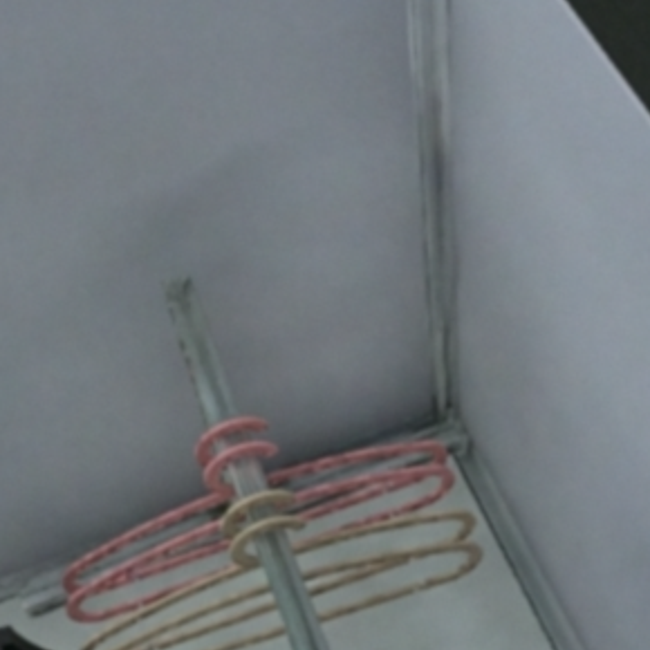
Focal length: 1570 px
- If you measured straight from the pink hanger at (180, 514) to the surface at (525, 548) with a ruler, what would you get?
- 57 centimeters
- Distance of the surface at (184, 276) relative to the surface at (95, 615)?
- 36 centimeters
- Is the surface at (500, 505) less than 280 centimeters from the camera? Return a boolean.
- true
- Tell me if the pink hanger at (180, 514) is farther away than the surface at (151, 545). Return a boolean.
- false
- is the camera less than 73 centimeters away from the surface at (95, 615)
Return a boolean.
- false
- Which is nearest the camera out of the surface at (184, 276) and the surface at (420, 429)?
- the surface at (184, 276)
